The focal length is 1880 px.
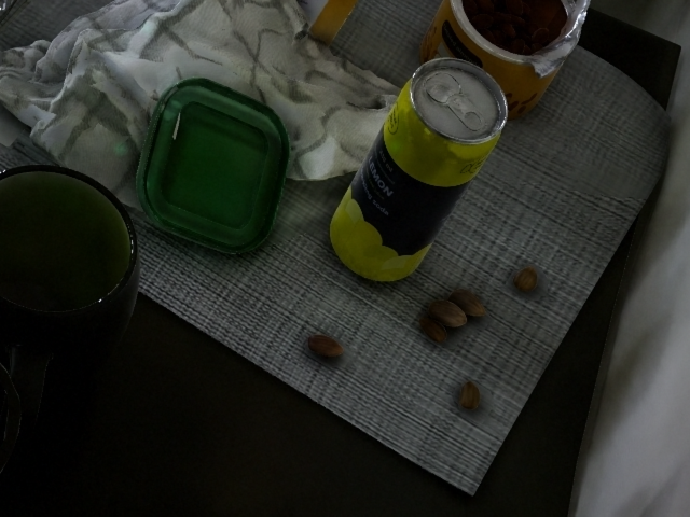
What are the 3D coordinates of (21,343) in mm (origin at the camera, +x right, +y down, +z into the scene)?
(-154, 40, 892)

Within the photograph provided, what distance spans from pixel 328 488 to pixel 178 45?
0.259 meters

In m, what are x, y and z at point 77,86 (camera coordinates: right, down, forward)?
(-0.148, -0.095, 1.034)

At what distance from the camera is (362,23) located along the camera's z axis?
3.887ft

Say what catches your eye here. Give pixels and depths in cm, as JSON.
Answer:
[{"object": "green square container", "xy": [245, 165], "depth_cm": 106.6}, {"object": "yellow drink can", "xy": [419, 191], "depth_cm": 100.0}, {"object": "almond", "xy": [329, 344], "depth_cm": 104.0}]

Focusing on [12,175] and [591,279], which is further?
[591,279]

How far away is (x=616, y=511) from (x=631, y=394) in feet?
0.287

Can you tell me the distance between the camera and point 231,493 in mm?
985

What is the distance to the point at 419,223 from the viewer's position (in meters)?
1.025

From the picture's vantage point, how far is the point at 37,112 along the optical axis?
103.8 centimetres

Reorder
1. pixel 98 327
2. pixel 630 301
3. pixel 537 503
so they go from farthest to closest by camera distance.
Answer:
pixel 630 301
pixel 537 503
pixel 98 327

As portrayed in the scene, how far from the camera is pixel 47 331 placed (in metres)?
0.888

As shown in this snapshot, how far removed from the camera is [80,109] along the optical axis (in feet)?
3.383

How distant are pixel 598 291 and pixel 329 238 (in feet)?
0.559

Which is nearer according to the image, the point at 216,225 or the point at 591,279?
the point at 216,225

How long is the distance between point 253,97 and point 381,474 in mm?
230

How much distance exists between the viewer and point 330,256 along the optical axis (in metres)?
1.082

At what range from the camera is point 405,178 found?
99.6 centimetres
